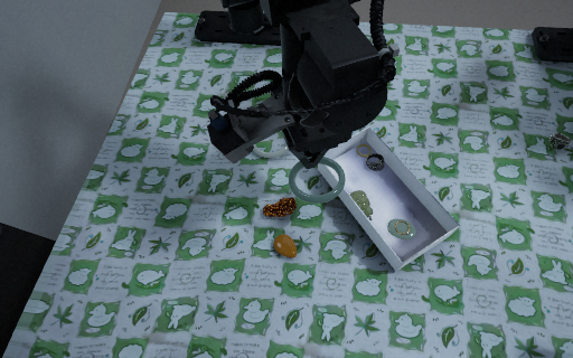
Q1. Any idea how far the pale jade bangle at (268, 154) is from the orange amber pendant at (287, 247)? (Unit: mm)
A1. About 153 millimeters

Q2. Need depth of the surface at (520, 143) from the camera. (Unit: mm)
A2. About 591 millimeters

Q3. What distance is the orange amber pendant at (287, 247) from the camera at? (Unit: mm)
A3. About 520 millimeters

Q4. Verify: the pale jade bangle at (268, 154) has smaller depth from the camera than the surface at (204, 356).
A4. Nope

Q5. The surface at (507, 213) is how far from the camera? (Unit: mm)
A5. About 540 millimeters

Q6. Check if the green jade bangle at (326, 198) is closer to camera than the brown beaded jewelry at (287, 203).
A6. Yep

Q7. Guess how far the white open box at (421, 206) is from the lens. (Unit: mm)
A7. About 543 millimeters

